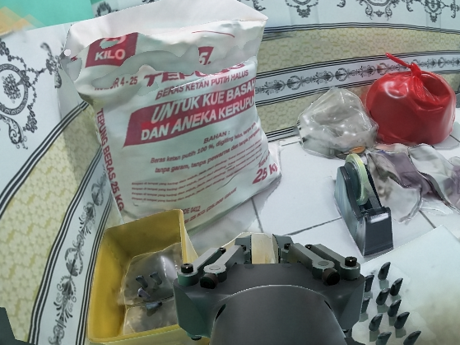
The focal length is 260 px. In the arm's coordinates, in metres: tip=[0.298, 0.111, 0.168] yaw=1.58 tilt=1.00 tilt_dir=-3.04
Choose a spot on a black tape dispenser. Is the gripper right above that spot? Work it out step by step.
Black tape dispenser: at (362, 215)
Spot straight below the gripper: (280, 316)
Gap right in the picture: about 0.158 m
Gap up in the picture: about 0.142 m
Picture right, in the arm's axes = (cos(yaw), sin(yaw)) = (cos(1.58), sin(1.58)) = (-0.009, 1.000)
Picture up, in the arm's axes = (-sin(yaw), cos(yaw)) = (-1.000, -0.009)
Move = gap right * picture right + gap up * picture up = 0.158 * (-0.009, 1.000) + 0.142 * (-1.000, -0.009) = (-0.143, 0.157) m
Target = tip + move = (0.298, 0.111) + (-0.143, 0.157) = (0.155, 0.268) m
Distance to move = sqrt((-0.143)^2 + 0.157^2) = 0.212 m
Lined up (within 0.02 m)? 0.212 >= 0.02, so no
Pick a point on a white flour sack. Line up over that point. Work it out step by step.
White flour sack: at (177, 58)
Spot straight below the gripper: (280, 316)
Gap right in the picture: about -0.098 m
Gap up in the picture: about 0.239 m
Picture right, in the arm's axes = (cos(yaw), sin(yaw)) = (cos(1.58), sin(1.58)) = (-0.009, 1.000)
Picture up, in the arm's axes = (-sin(yaw), cos(yaw)) = (-1.000, -0.009)
Move = gap right * picture right + gap up * picture up = -0.098 * (-0.009, 1.000) + 0.239 * (-1.000, -0.009) = (-0.238, -0.100) m
Target = tip + move = (0.298, 0.111) + (-0.238, -0.100) = (0.060, 0.011) m
Distance to move = sqrt((-0.238)^2 + (-0.100)^2) = 0.258 m
Lined up before moving (within 0.02 m)? 0.258 >= 0.02, so no
